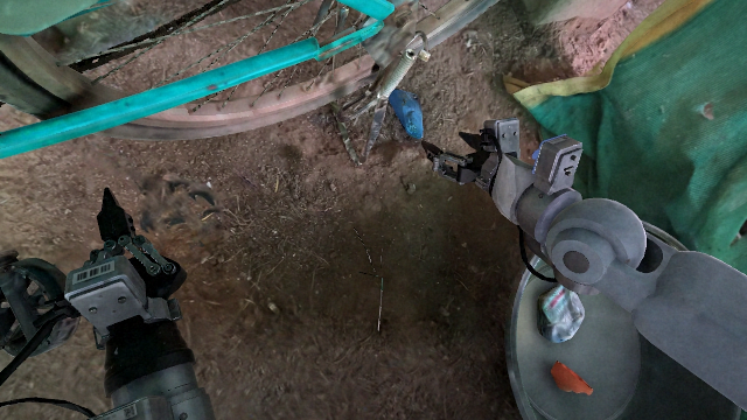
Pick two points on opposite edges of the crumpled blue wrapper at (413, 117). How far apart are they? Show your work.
Real size ≈ 9.1 cm
Edges: (399, 89), (422, 135)
Apparent size = sqrt((422 - 399)^2 + (135 - 89)^2) = 51 px
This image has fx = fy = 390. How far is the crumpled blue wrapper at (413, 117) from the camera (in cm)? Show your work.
Depth = focal length * real size / apparent size = 390 * 9.1 / 51 = 69.6 cm
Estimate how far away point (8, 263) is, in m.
0.405
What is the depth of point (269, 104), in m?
0.560
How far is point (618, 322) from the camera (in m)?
0.737
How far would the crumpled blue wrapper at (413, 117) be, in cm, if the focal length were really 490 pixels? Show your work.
Depth = focal length * real size / apparent size = 490 * 9.1 / 51 = 87.4 cm
